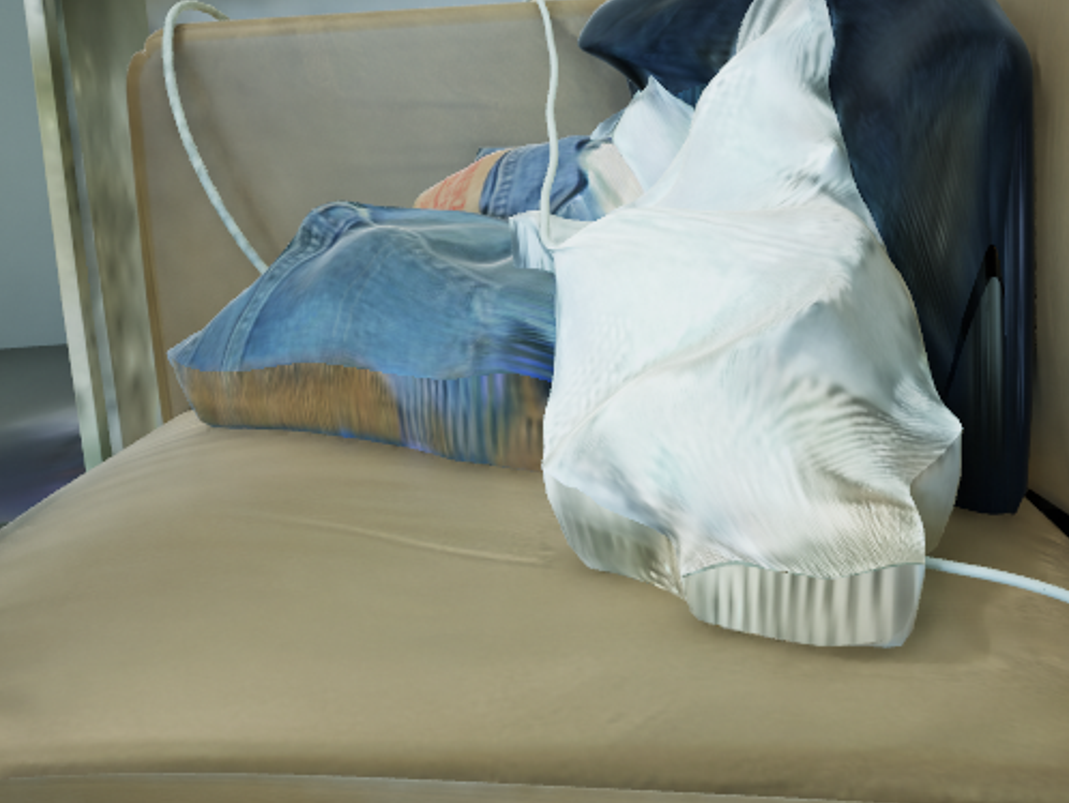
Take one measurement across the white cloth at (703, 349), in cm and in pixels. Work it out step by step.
Actual size ≈ 15.9 cm
Endpoints: (549, 399), (905, 285)
Size in the image = √((905 − 549)² + (399 − 285)²) = 374 px
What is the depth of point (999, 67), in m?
0.628
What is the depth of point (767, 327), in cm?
49.6
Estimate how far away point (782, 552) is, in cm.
45.5
